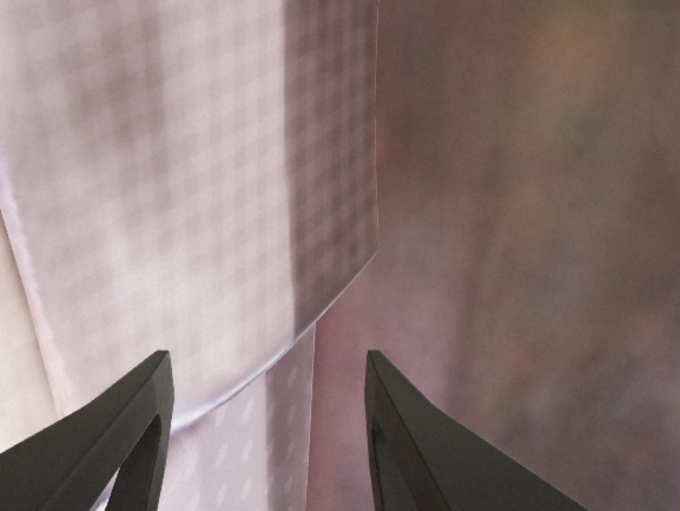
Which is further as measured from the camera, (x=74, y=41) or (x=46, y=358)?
(x=46, y=358)

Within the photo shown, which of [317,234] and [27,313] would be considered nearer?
[27,313]

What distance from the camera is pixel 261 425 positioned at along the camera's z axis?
1.486 ft

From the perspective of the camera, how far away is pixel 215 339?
31.4cm

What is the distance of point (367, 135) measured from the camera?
0.41 m

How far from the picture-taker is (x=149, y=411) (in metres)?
0.12

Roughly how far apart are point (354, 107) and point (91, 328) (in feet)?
0.71

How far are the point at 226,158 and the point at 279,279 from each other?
0.09 metres

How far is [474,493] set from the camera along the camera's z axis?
0.273ft

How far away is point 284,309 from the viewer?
1.185ft

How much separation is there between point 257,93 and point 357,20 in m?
0.11

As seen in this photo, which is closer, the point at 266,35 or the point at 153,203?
the point at 153,203

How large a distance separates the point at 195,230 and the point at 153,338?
51 mm

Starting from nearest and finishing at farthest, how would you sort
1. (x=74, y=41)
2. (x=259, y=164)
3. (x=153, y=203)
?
(x=74, y=41) < (x=153, y=203) < (x=259, y=164)

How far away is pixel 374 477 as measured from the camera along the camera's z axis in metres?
0.14

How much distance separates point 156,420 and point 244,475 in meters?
0.33

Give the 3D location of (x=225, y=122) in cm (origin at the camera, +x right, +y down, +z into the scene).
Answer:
(-5.2, -6.0, 28.3)

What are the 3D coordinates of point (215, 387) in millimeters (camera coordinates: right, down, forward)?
(-64, 68, 323)

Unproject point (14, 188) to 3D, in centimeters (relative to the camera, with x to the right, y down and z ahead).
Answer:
(-10.3, -2.1, 19.5)

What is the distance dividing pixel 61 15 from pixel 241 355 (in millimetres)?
198

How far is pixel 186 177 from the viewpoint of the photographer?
0.27 m

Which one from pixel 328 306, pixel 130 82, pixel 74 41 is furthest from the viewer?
pixel 328 306

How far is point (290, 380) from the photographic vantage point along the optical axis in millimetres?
487
